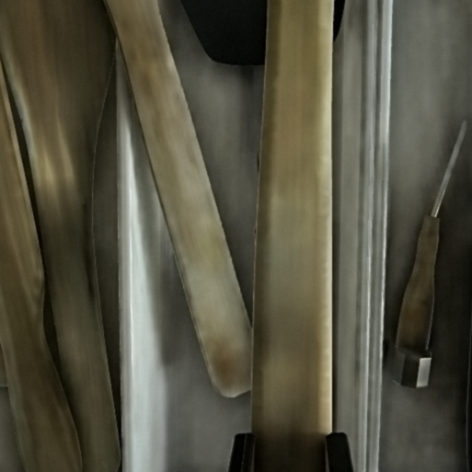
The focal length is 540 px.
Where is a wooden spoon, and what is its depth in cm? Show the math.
Position in the image: (292, 154)
Edges: (256, 220), (332, 221)
Size in the image = √((332 - 256)² + (221 - 220)²) = 76 px
Real size ≈ 2.1 cm
Distance from the camera = focal length · real size / size in the image = 540 · 2.1 / 76 = 14.9 cm
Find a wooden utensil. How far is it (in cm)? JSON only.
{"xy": [138, 6], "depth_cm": 19.4}
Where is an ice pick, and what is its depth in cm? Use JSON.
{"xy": [415, 351], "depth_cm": 23.5}
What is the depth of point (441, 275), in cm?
25.0
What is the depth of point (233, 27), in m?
0.218
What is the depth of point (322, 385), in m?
0.155
